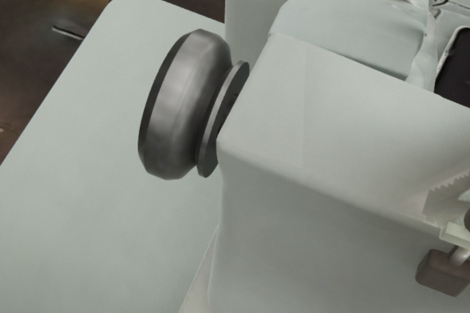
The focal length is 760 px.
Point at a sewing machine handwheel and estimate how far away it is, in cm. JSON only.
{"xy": [180, 115], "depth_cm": 37.9}
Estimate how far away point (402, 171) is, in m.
0.359
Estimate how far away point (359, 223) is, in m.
0.367
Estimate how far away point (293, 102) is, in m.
0.376
